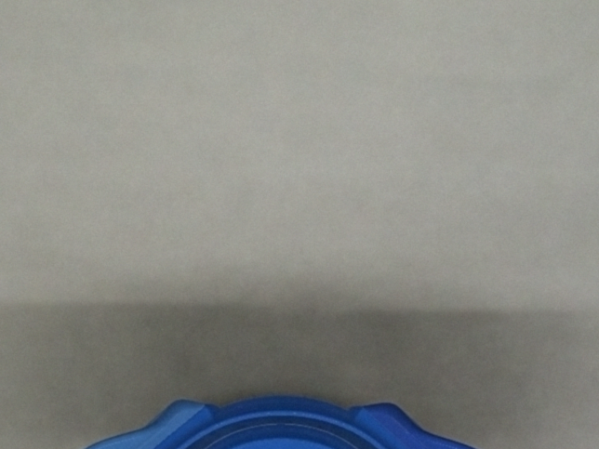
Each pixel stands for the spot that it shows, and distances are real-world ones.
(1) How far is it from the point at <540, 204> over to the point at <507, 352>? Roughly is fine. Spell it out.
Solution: four centimetres
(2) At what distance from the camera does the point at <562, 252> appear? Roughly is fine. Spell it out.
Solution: sixteen centimetres
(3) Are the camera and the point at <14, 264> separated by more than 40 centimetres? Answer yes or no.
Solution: no
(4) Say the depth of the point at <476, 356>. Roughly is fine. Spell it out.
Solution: seventeen centimetres
